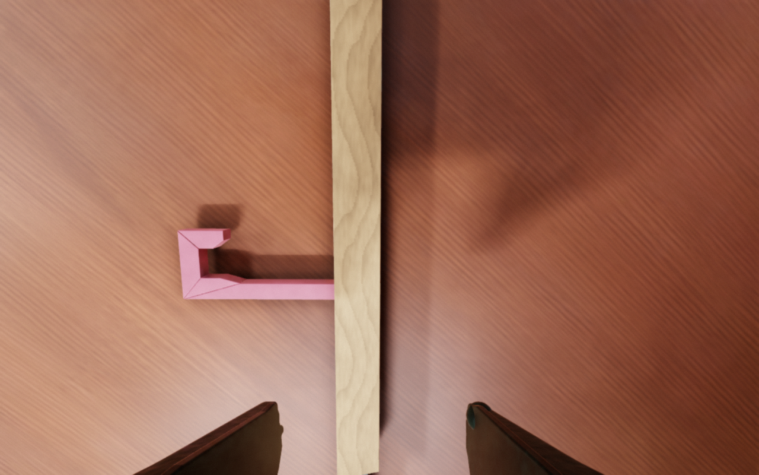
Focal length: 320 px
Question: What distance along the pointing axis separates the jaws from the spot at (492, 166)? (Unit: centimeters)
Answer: 4.9 centimeters from the fingertips.

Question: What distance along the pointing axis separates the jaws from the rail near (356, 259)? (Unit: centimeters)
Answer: 3.4 centimeters from the fingertips.

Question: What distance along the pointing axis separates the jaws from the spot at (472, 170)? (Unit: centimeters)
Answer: 4.9 centimeters from the fingertips.

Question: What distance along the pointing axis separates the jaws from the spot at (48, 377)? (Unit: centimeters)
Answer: 4.7 centimeters from the fingertips.

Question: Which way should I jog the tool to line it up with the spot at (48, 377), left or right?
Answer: Left, that's it.

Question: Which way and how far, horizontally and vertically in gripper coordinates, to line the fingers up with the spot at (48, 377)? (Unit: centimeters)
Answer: Shift 13.4 centimeters to the left and 1.7 centimeters down.

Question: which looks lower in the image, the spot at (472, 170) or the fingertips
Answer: The fingertips are lower in the image.

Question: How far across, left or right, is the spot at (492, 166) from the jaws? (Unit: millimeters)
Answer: 44 millimeters to the right.

